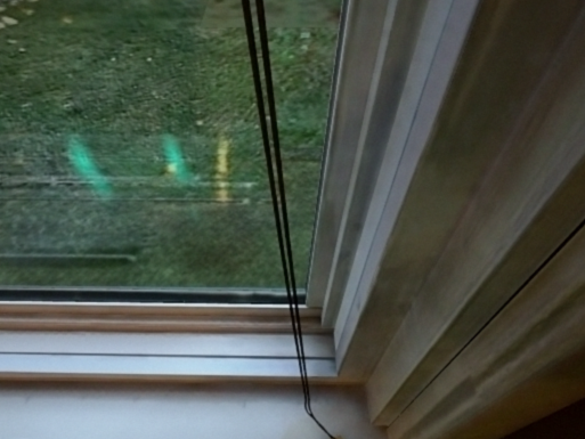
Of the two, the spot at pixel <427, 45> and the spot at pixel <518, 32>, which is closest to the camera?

The spot at pixel <518, 32>

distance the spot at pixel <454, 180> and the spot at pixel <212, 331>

Roughly 27.0 centimeters

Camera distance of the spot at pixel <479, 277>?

Roughly 16.5 centimeters

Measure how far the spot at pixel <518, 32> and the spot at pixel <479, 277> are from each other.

Roughly 9.2 centimeters

